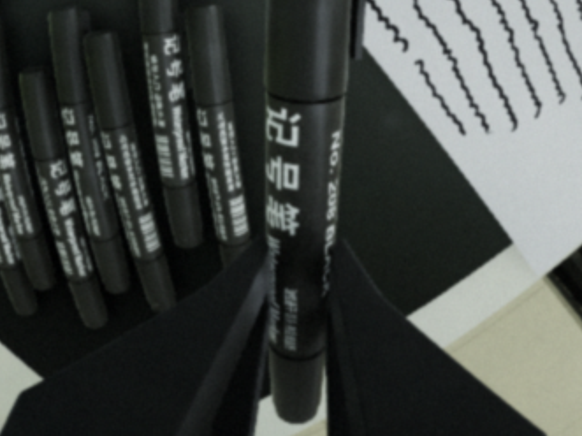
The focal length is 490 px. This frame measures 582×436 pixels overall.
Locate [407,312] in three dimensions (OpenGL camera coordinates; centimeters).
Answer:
(6.2, -5.3, -26.3)

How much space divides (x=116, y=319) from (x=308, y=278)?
0.630 ft

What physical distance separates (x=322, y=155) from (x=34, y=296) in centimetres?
22.5

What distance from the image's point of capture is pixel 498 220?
238mm

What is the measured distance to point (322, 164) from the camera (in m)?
0.091

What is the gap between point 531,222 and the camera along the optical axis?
0.785 feet

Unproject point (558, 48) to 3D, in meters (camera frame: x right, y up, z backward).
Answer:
(0.125, 0.074, -0.195)

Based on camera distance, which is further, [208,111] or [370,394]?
[208,111]

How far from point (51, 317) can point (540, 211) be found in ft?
0.907

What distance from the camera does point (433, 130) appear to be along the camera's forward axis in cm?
21.3

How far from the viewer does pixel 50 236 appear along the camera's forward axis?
0.237m

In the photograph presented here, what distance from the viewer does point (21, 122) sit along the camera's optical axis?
0.207 m

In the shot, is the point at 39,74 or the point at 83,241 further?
the point at 83,241

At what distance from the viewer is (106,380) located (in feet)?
0.176

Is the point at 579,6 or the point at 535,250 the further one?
the point at 535,250

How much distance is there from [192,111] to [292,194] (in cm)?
12.7

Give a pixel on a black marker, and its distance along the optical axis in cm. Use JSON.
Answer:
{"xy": [303, 155], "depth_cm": 8.9}

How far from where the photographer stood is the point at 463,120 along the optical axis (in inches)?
8.29
